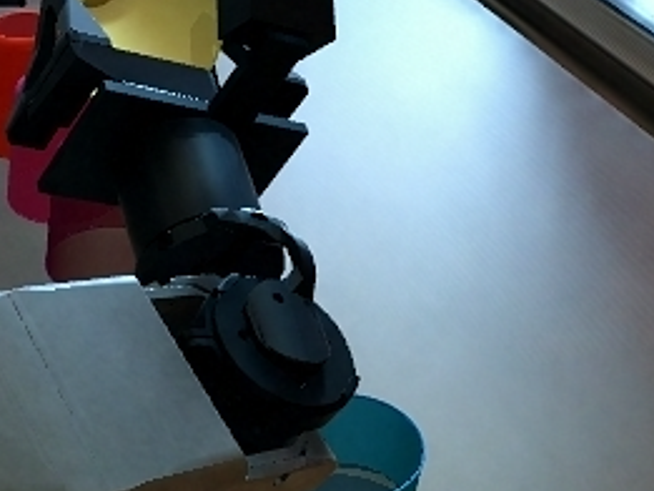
The spot at pixel column 174, row 364 is at a depth of 595 millimeters.
A straight line from the spot at pixel column 11, row 256 to the spot at pixel column 174, row 364 would be 461 millimeters long.
The distance from the camera to the spot at pixel column 244, row 23 comes out to 650 millimeters.
The camera sees the spot at pixel column 236, row 339 at a depth of 619 millimeters.
Depth comparison of the spot at pixel column 114, row 339 and the spot at pixel column 11, row 256: the farther is the spot at pixel column 11, row 256.
